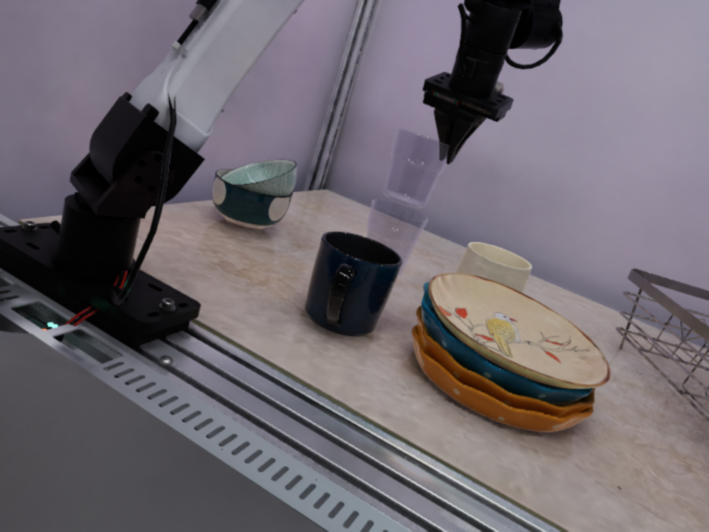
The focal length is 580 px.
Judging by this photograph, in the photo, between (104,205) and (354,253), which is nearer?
(104,205)

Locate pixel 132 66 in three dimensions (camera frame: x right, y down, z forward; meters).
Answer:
(-0.288, -0.259, 0.754)

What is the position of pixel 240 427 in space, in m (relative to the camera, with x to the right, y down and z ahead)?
(-0.082, 0.115, 0.416)

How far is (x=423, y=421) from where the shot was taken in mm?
501

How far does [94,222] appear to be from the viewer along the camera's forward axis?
476mm

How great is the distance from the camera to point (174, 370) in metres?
0.47

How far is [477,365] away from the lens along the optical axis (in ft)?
1.72

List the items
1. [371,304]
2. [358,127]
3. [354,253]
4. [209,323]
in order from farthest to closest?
[358,127] > [354,253] > [371,304] > [209,323]

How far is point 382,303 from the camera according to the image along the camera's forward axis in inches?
24.03

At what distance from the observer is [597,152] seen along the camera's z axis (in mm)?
1054

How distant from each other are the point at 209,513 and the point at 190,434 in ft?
0.24

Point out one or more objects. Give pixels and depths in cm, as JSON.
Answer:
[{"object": "pale green bowl", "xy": [270, 182], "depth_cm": 78.7}, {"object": "metal wire dish rack", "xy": [654, 279], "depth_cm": 83.3}, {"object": "clear drinking glass", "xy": [422, 163], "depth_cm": 76.4}, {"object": "dark green spotted bowl", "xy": [259, 212], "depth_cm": 79.9}, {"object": "cream plate", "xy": [519, 320], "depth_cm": 65.2}, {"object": "dark blue mug", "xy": [346, 268], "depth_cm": 55.8}]

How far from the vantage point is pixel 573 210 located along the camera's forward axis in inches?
42.82

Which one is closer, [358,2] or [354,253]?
[354,253]

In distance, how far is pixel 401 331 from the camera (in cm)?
66.6

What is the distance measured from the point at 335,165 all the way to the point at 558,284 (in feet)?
1.75

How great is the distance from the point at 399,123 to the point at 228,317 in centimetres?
75.5

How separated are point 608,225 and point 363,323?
0.66m
